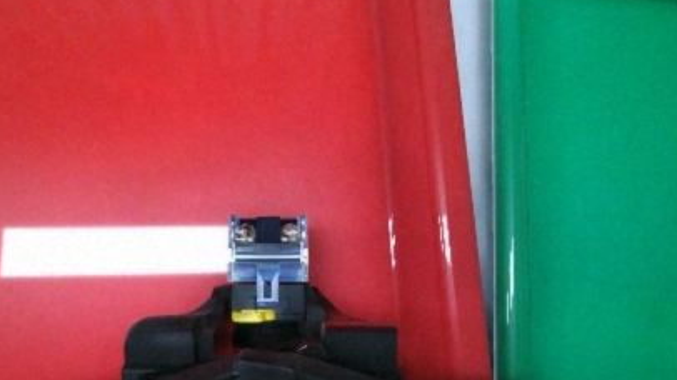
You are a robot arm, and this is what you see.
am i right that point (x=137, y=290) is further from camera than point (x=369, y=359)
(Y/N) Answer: Y
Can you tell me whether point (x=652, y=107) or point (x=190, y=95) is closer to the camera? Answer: point (x=190, y=95)
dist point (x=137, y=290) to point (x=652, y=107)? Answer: 0.256m
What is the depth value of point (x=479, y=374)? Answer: 0.189m
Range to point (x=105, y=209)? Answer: 0.198m
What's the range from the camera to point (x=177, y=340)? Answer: 0.123m
